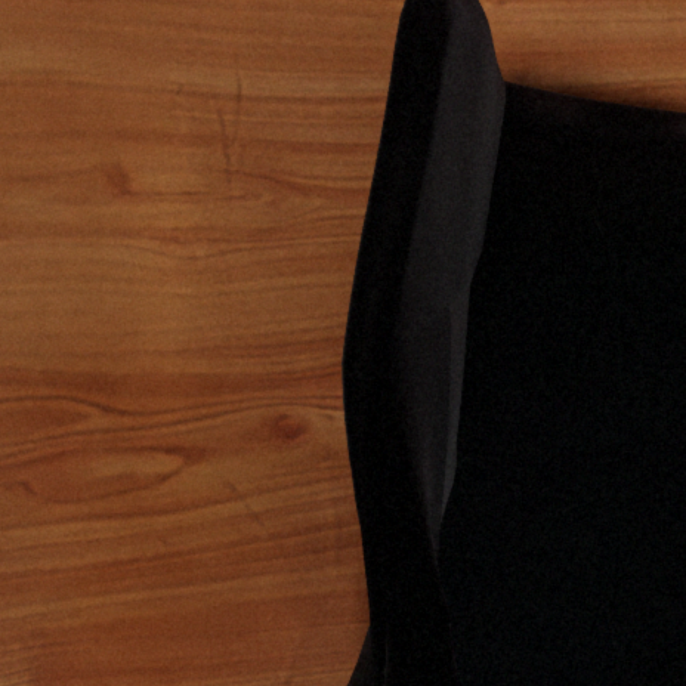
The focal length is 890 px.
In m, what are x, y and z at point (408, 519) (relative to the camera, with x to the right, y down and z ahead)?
(0.009, 0.023, 0.116)

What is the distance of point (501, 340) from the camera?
0.250 meters

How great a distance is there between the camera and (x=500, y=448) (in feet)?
0.847

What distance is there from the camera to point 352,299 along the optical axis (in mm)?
118

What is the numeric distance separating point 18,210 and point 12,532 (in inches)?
3.60

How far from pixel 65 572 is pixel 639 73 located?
220mm

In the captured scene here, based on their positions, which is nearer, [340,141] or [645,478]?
[340,141]

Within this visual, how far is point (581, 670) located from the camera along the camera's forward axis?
28.3 cm

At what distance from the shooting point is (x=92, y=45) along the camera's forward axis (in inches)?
9.10

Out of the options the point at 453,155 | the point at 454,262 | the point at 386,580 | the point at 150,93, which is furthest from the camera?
the point at 150,93

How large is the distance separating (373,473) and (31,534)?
177mm

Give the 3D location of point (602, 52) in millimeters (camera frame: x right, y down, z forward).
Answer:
(74, -83, 248)

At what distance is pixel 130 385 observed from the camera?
9.94 inches

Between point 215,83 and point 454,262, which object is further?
point 215,83

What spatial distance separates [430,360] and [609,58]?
0.140 metres

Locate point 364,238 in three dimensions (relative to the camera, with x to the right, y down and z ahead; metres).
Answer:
(0.003, -0.014, 0.117)

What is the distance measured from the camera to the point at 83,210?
0.240 metres

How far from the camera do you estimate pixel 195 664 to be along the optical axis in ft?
0.901

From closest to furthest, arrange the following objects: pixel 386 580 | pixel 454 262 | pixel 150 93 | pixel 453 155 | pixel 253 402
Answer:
pixel 386 580
pixel 453 155
pixel 454 262
pixel 150 93
pixel 253 402

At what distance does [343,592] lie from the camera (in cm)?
27.6

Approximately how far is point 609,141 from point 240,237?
0.349 ft

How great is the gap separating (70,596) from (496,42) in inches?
7.90

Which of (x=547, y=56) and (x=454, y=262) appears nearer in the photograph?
(x=454, y=262)
